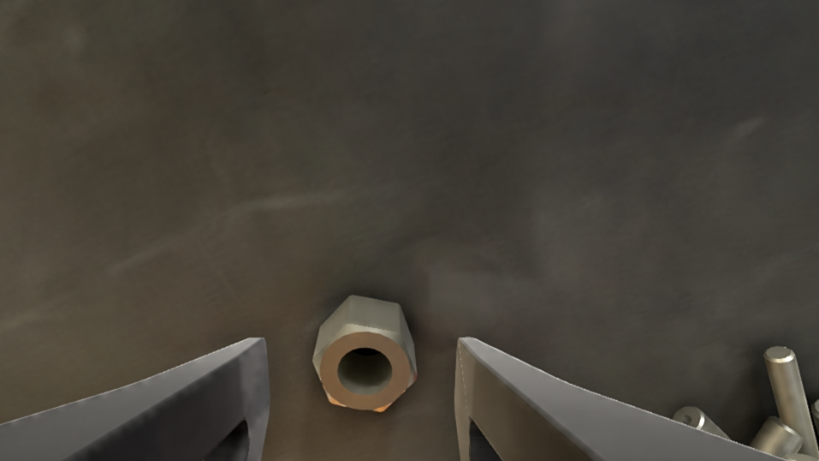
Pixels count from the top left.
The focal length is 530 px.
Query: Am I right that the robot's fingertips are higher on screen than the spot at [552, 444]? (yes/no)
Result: Yes.
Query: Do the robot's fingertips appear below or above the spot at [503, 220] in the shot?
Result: Below.
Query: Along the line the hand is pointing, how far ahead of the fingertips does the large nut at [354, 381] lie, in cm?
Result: 0.7cm.
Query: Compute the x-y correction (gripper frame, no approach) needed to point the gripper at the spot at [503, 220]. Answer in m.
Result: Right by 0.027m and up by 0.022m.
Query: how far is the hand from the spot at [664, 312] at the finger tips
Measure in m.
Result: 0.064m.
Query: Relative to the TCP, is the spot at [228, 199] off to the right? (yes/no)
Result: No.
